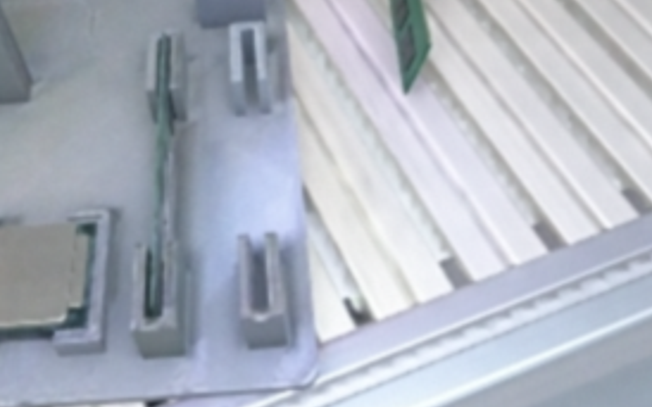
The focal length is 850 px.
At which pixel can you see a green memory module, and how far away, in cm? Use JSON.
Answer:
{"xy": [160, 179], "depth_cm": 31.6}

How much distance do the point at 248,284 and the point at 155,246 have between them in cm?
3.6

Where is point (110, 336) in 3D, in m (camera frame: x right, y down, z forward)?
(-0.079, 0.048, 0.304)

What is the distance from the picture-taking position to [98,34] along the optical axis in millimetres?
396

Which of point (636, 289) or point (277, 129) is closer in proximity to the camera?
point (636, 289)

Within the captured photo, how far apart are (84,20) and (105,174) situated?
0.325ft

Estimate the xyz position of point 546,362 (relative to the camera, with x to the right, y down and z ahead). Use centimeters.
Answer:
(7.5, 5.5, 30.4)

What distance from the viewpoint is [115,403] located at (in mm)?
293

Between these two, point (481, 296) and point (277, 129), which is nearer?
point (481, 296)

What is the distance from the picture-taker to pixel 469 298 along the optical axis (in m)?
0.317

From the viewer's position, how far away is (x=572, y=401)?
0.422 meters

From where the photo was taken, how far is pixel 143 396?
0.291 m

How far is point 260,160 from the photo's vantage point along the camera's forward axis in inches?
13.75

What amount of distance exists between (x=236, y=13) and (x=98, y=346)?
0.173m

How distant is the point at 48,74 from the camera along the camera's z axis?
0.381 meters

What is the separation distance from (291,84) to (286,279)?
99 mm

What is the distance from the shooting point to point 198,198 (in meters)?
0.339
